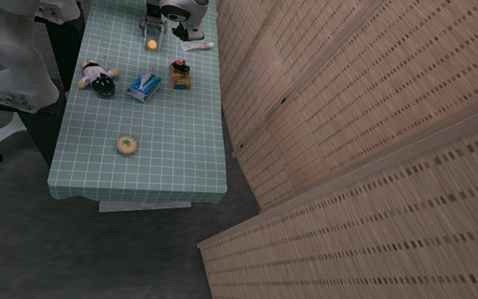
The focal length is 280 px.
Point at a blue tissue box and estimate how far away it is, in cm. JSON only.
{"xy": [154, 85], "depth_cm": 129.2}
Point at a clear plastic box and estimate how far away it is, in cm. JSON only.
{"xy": [162, 30], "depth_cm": 141.3}
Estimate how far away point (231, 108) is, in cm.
214.6
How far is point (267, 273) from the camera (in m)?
1.074
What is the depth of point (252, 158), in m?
1.951
